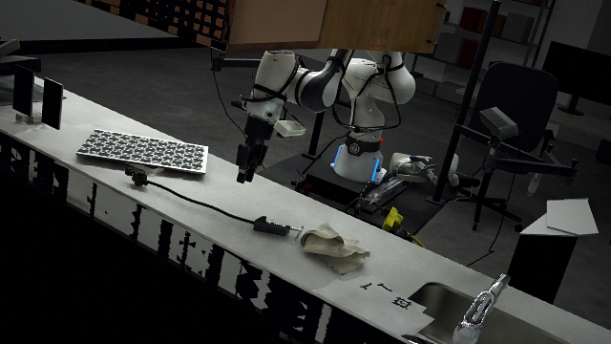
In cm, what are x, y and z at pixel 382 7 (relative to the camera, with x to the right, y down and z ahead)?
(19.2, -41.2, 165.9)

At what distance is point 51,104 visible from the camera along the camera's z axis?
1596 millimetres

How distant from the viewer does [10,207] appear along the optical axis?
1.80m

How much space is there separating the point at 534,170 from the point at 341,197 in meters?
0.65

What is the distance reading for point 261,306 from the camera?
137.4cm

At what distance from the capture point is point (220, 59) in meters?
2.17

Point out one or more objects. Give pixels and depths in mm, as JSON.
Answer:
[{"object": "white panel", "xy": [582, 219], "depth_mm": 2713}, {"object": "checkerboard calibration board", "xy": [163, 158], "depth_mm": 2017}, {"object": "cream towel", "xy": [334, 245], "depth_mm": 1650}, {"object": "black clamp", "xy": [270, 227], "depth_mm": 1712}]

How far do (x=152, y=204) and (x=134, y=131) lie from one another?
0.58 metres

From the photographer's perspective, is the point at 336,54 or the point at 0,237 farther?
the point at 0,237

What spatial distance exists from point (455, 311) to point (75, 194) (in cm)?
98.8

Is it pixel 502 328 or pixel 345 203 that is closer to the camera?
pixel 502 328

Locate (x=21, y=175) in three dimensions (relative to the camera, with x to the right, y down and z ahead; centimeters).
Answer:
(-73.6, 0.9, 171.9)

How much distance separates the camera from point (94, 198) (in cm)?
157.8

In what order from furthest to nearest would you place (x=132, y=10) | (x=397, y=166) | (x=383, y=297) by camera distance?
(x=397, y=166)
(x=383, y=297)
(x=132, y=10)

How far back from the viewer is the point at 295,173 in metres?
2.33

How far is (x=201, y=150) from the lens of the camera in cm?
218.1

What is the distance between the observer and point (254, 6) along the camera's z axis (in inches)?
51.28

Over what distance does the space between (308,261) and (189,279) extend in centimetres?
30.7
